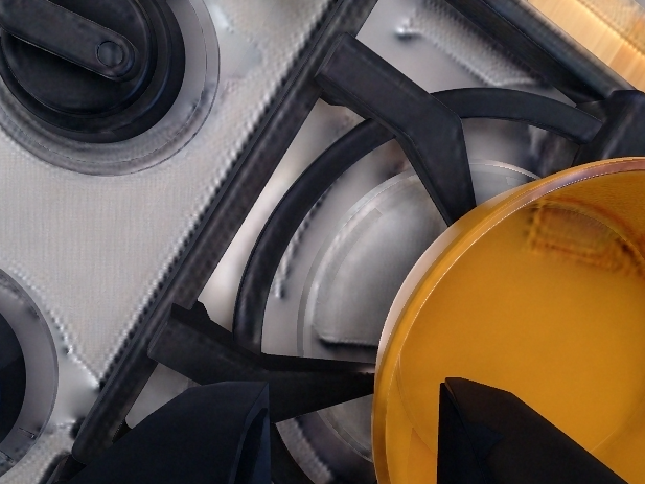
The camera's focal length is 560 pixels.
wrist-cam fingertip alignment to pixel <476, 181> (cm) = right by 3, then up by 4
pixel <641, 129> side relative to gripper (left/right) = right
EE vertical move in image to aim at pixel <21, 253> = up
gripper lateral delta to pixel <21, 253> (cm) = left by 7
Aim at pixel <641, 129> image vertical direction = up
fingertip plane to pixel <476, 181> (cm) = 6
